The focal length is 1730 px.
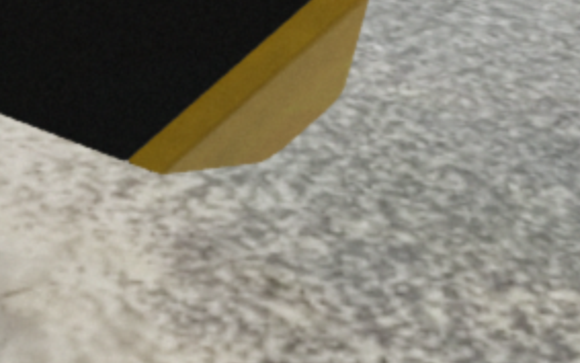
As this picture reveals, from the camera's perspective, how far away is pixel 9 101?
0.190 meters

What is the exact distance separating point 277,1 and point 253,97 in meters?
0.012

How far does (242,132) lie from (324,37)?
0.017 m

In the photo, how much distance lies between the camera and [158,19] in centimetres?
19.2

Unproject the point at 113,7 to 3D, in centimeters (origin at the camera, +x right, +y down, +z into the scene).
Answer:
(-1.9, -1.9, 18.9)

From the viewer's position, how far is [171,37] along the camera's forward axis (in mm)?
194

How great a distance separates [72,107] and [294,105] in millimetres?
36

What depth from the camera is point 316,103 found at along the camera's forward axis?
8.96 inches

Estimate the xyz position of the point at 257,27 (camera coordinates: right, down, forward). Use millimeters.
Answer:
(-4, -18, 198)

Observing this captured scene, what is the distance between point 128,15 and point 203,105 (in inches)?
0.61

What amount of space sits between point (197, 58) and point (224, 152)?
2.1cm

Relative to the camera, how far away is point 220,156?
215 millimetres

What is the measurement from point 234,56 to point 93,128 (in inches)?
0.71

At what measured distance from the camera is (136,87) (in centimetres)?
19.5

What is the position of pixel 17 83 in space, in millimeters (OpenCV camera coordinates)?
(-30, -11, 189)

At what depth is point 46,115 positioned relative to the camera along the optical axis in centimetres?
19.3

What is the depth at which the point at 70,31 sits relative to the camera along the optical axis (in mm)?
189

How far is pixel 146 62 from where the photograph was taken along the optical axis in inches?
7.65
